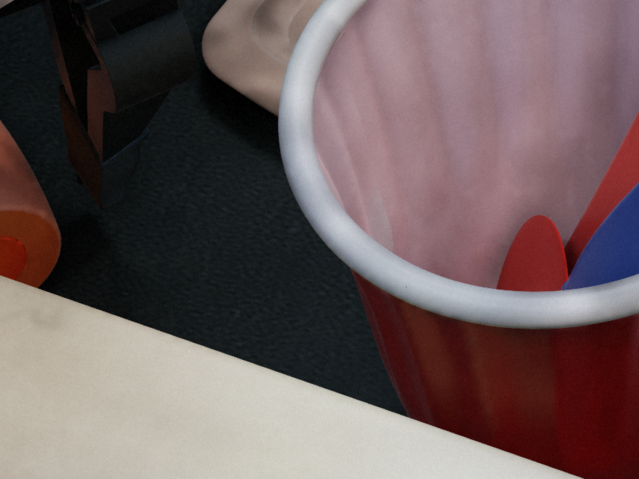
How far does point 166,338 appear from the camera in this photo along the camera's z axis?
1.413ft

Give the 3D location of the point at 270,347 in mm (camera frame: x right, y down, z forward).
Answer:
(-11, 25, 566)

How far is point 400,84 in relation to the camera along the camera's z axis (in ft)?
1.620

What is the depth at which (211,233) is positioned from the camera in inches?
23.14

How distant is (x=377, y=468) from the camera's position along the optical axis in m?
0.409

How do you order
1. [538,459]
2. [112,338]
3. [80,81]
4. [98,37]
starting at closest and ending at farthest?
[112,338] → [538,459] → [98,37] → [80,81]

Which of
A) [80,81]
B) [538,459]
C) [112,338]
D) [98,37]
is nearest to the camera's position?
[112,338]

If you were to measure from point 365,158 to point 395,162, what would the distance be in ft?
0.048

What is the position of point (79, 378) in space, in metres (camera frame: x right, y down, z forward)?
(-0.042, 0.024, 0.427)

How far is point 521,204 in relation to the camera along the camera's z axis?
21.02 inches

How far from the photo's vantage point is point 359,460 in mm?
411

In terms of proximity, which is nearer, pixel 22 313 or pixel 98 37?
pixel 22 313

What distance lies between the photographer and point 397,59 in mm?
489

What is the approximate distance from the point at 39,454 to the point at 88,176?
6.50 inches

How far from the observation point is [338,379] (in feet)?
1.831

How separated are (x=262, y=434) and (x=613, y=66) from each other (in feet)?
0.438

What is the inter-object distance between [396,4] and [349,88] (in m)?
0.019

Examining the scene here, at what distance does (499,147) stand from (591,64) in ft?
0.096

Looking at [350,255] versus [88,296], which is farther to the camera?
[88,296]

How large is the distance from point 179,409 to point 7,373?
0.033 metres

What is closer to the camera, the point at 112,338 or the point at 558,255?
the point at 112,338

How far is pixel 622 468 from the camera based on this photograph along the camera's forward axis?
486 mm

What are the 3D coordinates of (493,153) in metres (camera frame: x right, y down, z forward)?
(0.037, -0.019, 0.521)
